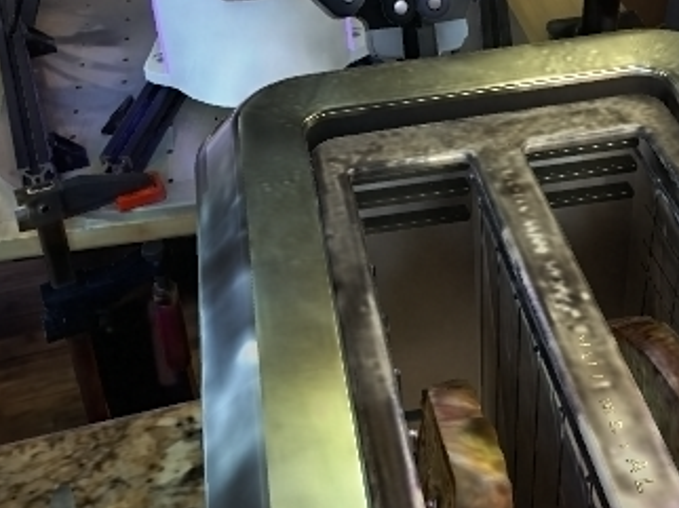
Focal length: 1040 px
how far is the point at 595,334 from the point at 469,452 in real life 4.2 cm
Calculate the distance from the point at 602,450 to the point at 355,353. 6.4 cm
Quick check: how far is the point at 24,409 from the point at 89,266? 103.0 cm
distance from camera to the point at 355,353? 25.8 cm
